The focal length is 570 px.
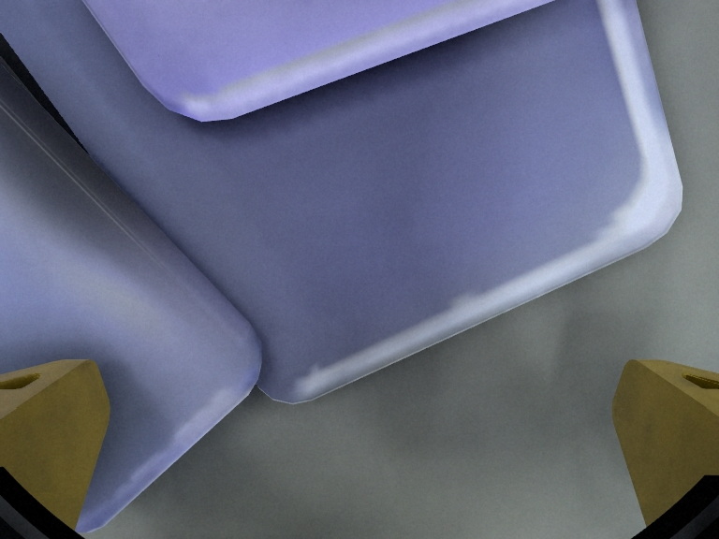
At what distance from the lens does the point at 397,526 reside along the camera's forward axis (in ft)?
0.548

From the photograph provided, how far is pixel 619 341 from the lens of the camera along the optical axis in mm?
134

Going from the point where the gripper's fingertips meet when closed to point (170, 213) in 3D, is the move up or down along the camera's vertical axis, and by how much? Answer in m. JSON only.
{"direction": "up", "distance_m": 0.031}

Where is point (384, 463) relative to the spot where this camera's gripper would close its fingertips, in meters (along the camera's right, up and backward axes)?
(0.006, -0.032, -0.050)

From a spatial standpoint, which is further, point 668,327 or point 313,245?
point 668,327

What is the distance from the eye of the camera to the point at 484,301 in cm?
11.4

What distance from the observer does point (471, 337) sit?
13.3 cm

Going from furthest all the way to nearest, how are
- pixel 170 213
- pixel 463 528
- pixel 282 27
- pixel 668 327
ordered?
pixel 463 528, pixel 668 327, pixel 170 213, pixel 282 27

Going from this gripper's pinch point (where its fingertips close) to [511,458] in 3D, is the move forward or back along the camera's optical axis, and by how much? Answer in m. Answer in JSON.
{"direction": "forward", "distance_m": 0.050}

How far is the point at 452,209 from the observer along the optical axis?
0.341 feet

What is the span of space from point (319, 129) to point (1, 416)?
6.3 cm

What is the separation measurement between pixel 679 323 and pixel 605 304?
1.9cm

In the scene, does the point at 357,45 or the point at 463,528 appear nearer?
the point at 357,45

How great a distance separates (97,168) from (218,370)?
0.043 meters

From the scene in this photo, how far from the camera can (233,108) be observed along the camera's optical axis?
0.086 meters

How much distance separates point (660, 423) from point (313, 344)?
0.213 ft

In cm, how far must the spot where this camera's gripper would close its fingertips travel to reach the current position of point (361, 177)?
3.7

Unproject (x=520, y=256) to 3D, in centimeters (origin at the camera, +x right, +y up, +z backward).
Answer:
(3.1, 0.2, -10.9)

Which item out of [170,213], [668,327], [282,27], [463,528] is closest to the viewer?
[282,27]

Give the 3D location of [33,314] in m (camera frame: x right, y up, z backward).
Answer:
(-0.059, -0.008, -0.104)

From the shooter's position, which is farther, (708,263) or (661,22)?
(708,263)

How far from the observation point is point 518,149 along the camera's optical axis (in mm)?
98

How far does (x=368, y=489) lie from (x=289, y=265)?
0.081 meters

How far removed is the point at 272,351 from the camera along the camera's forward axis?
4.72 inches

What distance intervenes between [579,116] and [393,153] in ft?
0.104

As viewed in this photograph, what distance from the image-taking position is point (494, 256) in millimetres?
109

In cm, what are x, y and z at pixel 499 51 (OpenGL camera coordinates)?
(2.2, 3.5, -9.0)
